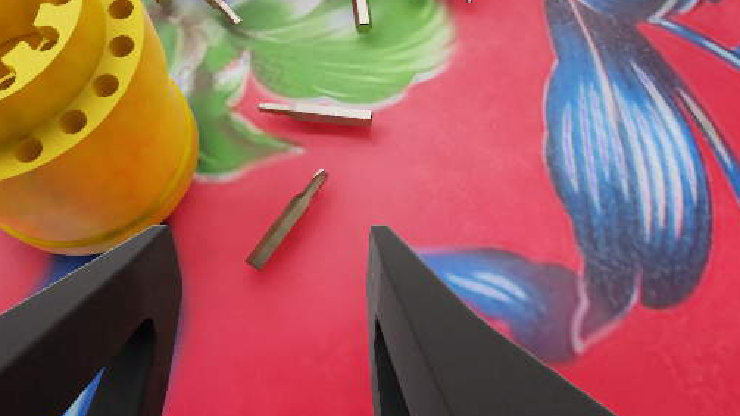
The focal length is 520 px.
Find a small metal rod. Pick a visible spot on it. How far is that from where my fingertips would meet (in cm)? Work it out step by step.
Where the fingertips would meet: at (272, 255), depth ≈ 8.7 cm
Small metal rod: at (296, 203), depth ≈ 11.4 cm
Forward = object depth - fingertip depth = 11.4 - 8.7 = 2.7 cm
Right of the fingertips ≈ 0.2 cm
Down from the fingertips ≈ -0.9 cm
Distance = √(forward² + right² + down²) = √(2.7² + 0.2² + (-0.9)²) = 2.9 cm
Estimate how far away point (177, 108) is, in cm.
10.9
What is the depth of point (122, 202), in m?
0.10
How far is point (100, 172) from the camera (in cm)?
8.7
